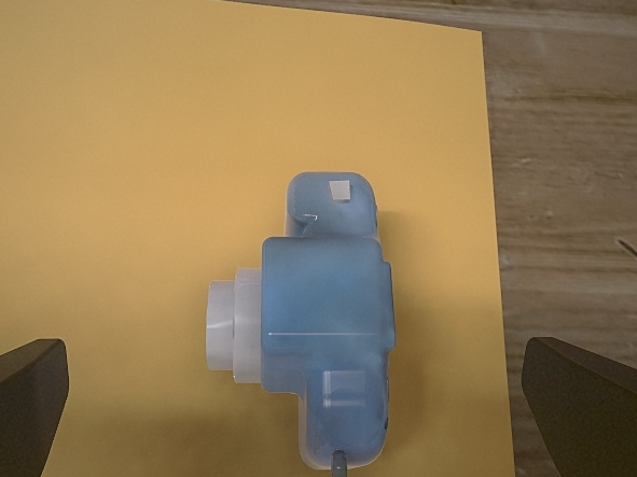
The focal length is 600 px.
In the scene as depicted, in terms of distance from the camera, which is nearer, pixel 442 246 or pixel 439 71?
pixel 442 246

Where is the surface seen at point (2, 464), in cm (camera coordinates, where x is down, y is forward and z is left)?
(3.0, 8.0, 4.2)

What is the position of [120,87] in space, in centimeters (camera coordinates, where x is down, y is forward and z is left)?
(-5.9, 23.4, 7.7)

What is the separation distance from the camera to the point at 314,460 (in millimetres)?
151

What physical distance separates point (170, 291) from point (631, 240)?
175 mm

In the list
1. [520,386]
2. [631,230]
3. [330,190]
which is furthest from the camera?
[631,230]

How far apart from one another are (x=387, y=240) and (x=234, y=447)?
0.089m

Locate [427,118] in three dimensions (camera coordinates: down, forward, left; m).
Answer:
(-0.048, 0.244, -0.044)

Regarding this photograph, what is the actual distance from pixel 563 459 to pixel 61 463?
14.7 cm

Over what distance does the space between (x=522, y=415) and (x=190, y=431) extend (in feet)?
0.361

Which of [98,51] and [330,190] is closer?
[330,190]

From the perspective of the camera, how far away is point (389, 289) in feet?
0.494

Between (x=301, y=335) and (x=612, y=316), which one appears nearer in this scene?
(x=301, y=335)

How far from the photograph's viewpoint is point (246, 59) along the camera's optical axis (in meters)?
0.245

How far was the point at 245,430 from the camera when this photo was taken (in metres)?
0.190

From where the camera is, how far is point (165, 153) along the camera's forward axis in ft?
0.738

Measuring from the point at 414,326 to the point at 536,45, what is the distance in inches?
5.71

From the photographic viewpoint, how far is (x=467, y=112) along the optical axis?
24.7 centimetres

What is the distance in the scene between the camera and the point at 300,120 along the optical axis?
0.237m

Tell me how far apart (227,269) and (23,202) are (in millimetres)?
76

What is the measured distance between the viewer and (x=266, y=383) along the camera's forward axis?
0.157 m

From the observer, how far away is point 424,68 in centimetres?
25.3

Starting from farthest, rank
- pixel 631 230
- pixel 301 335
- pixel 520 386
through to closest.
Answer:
pixel 631 230, pixel 520 386, pixel 301 335
